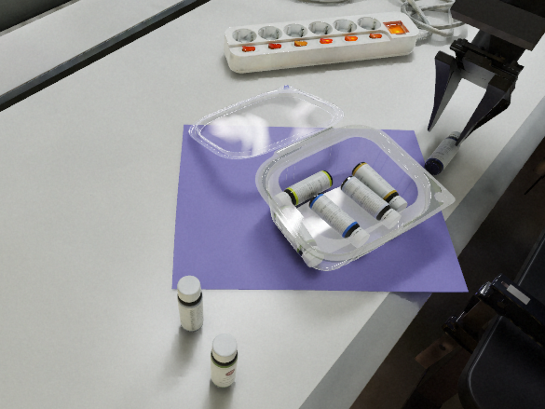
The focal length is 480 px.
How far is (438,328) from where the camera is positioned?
1.317m

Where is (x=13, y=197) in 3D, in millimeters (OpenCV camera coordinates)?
(-319, -9, 567)

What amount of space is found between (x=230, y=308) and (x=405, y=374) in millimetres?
873

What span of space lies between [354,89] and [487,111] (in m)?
0.217

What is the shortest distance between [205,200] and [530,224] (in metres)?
1.330

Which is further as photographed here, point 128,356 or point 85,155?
point 85,155

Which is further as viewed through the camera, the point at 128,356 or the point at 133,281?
the point at 133,281

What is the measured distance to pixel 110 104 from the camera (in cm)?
68.7

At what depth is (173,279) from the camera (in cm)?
51.9

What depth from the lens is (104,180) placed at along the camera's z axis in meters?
0.598

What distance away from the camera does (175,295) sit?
508 millimetres

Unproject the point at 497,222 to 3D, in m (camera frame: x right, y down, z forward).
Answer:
(0.702, 0.058, 1.570)

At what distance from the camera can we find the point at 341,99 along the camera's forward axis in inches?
29.15

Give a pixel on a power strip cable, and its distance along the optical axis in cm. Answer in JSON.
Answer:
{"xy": [438, 8], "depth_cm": 90.6}

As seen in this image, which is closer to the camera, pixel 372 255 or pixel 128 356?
pixel 128 356

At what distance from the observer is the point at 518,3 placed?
56.7cm

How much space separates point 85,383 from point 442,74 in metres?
0.528

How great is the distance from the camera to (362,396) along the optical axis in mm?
1181
